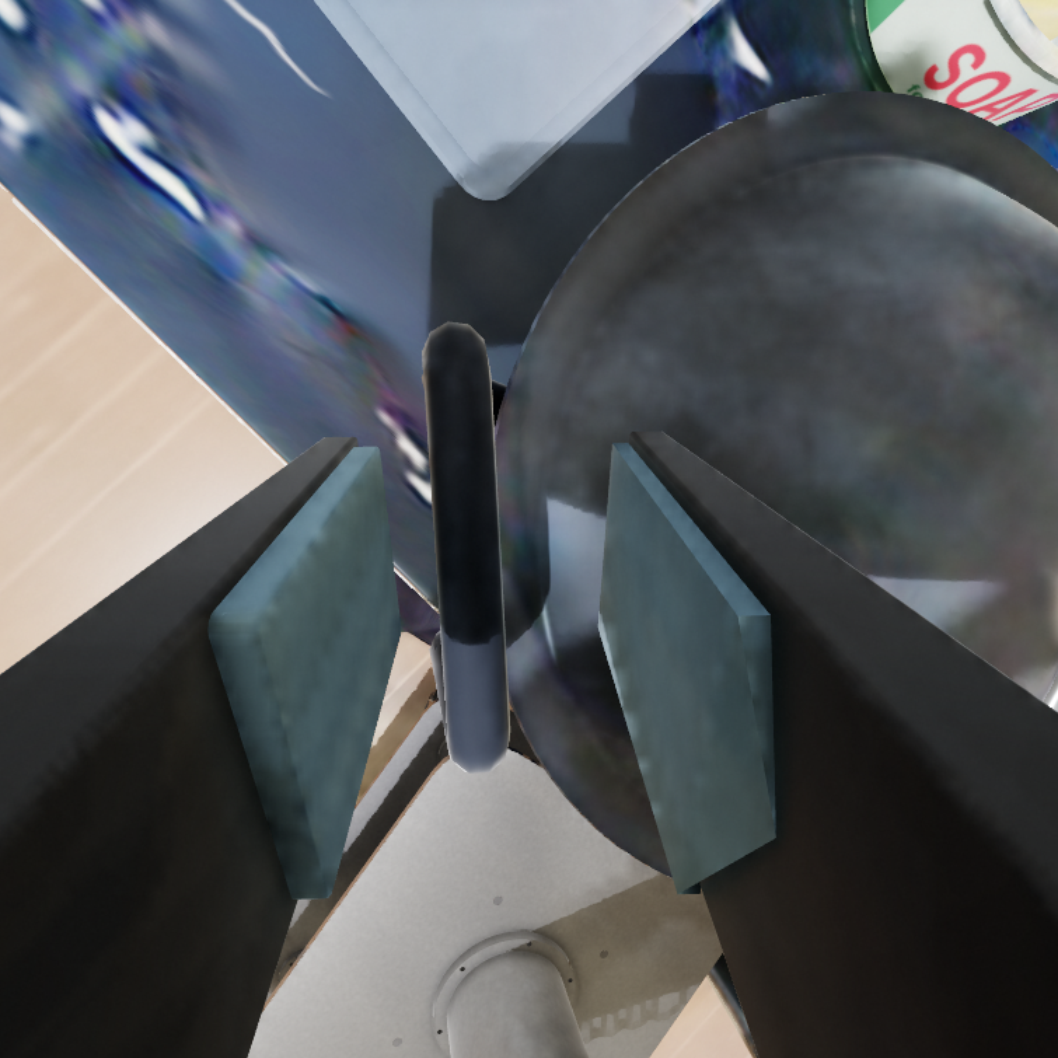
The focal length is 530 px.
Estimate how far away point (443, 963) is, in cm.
67.2
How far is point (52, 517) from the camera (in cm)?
87.7
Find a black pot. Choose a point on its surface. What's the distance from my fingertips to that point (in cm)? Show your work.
Where the fingertips would meet: at (496, 544), depth ≈ 7.2 cm
Black pot: at (460, 526), depth ≈ 7.0 cm
Ahead = object depth - fingertip depth = 7.0 - 7.2 = -0.2 cm
Right of the fingertips ≈ -0.5 cm
Down from the fingertips ≈ -0.2 cm
Straight-line distance = √(ahead² + right² + down²) = √((-0.2)² + (-0.5)² + (-0.2)²) = 0.6 cm
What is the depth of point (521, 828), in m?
0.672
